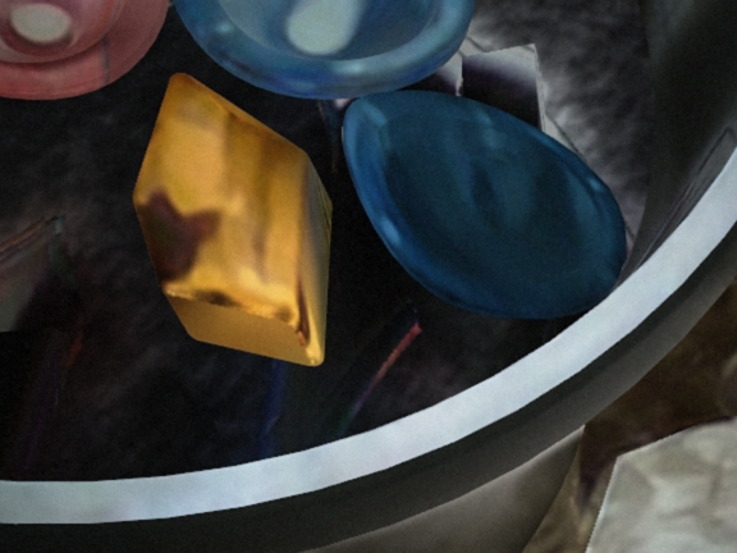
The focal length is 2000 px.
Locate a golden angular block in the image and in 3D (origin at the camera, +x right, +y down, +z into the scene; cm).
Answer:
[243,265], at (-3.5, -0.3, 56.9)

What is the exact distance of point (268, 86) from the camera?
2.021 ft

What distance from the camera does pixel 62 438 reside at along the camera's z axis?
0.57 metres

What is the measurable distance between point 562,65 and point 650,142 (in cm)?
4.1

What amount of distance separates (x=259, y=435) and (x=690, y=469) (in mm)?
178

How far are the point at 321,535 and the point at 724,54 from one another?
22.2 cm

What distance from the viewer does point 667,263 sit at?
496mm

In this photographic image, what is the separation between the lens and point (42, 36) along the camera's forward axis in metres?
0.65

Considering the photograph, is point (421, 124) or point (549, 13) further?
point (549, 13)

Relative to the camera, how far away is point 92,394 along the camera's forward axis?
1.918 ft

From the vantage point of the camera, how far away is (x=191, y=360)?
23.29 inches

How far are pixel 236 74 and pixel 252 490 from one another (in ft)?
0.64

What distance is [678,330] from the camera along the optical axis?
0.51m

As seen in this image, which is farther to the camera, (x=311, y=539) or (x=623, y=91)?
(x=623, y=91)

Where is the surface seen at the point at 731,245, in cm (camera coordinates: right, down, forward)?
(9.2, -0.8, 50.4)

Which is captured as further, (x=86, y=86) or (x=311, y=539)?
(x=86, y=86)

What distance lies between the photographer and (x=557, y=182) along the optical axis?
2.022ft

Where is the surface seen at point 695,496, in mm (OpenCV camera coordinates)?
(111, 75, 677)
